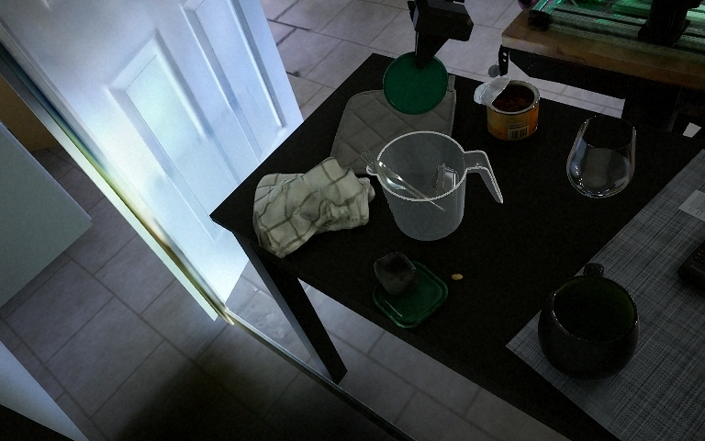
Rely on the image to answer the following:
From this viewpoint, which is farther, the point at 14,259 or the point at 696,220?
the point at 14,259

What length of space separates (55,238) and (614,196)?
77.70 inches

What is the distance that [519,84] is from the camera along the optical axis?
900mm

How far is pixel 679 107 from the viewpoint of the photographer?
39.48 inches

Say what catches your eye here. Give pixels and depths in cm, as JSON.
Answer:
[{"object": "black mug", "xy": [590, 308], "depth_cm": 65.9}, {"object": "green lid", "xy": [399, 87], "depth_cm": 72.0}, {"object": "checked towel", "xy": [314, 208], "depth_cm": 85.1}, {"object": "clear glass", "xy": [593, 148], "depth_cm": 71.8}, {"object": "opened can", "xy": [522, 126], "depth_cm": 87.7}]

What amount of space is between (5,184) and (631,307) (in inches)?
76.89

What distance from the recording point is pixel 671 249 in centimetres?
72.0

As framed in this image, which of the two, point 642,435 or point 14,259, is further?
point 14,259

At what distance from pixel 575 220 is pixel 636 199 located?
0.094 m

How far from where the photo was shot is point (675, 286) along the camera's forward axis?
2.255 ft

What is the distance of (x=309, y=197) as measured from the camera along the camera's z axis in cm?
84.9

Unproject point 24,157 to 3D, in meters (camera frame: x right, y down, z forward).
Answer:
(-1.130, -0.217, 1.845)

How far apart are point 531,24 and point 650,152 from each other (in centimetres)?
40.6

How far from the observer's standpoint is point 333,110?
3.466ft

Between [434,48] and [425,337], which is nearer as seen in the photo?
[434,48]

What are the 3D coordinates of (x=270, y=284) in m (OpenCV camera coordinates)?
(-0.169, 0.131, 1.101)

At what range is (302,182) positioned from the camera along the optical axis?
2.744 ft

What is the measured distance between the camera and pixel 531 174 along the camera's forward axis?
853 mm
